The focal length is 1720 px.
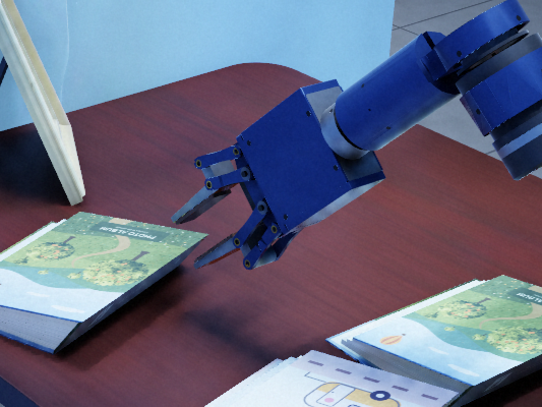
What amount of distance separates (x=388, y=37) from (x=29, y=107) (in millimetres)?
675

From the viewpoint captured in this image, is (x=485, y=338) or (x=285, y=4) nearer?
(x=485, y=338)

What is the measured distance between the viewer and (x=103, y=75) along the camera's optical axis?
1.762 m

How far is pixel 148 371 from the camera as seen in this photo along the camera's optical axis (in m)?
1.303

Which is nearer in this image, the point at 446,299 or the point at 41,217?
the point at 446,299

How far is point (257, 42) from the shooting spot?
1.896 m

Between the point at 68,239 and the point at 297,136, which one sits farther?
the point at 68,239

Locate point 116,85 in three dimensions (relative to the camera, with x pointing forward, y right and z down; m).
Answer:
(1.779, -0.160, -0.122)

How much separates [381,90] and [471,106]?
7.6 cm

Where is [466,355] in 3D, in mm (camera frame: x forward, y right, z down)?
(1286, 146, 114)

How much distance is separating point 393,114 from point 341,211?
41.4 centimetres

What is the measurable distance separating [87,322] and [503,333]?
31.9cm

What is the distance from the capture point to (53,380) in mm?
1285

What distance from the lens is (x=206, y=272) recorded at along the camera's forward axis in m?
1.449

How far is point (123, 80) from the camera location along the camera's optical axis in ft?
5.848

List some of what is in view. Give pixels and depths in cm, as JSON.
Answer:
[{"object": "green landscape photo album", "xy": [89, 260], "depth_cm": 139.1}]

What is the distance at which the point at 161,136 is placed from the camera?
5.546 ft

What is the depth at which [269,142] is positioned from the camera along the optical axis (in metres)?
1.245
